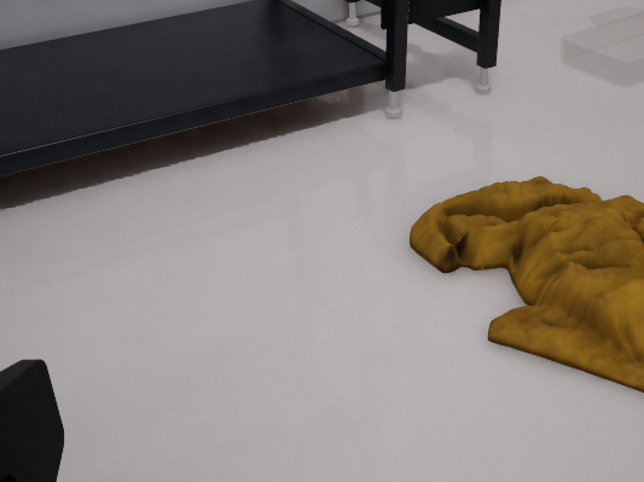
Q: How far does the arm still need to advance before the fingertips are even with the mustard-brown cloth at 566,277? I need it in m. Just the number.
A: 0.227
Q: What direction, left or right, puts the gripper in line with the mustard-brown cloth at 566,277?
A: right
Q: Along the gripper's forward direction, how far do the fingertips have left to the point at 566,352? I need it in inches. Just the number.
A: 7.7
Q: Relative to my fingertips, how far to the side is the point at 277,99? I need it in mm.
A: left by 63
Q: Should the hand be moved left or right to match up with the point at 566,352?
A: right
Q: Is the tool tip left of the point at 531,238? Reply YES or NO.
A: YES
